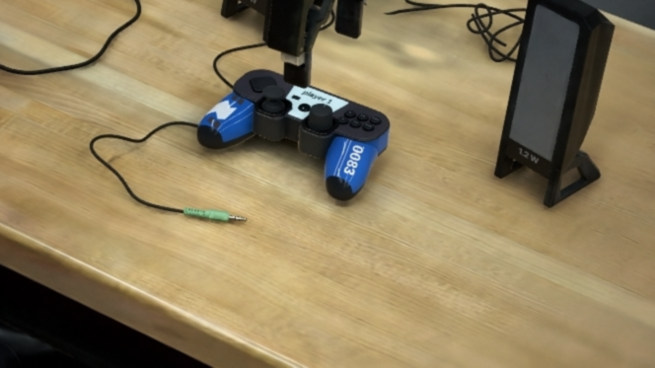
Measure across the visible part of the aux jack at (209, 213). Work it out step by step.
True size: about 5.1 cm
Opposite edges: (183, 210), (246, 219)
Apparent size = sqrt((246 - 183)^2 + (219 - 210)^2) = 64 px
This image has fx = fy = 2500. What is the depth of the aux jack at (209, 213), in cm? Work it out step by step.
Distance = focal length * true size / apparent size = 2500 * 5.1 / 64 = 199.2 cm
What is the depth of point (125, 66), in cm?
217.9
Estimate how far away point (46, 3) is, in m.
2.260
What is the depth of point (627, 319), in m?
1.915
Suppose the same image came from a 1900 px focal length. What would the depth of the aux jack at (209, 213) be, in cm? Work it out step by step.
Distance = focal length * true size / apparent size = 1900 * 5.1 / 64 = 151.4 cm
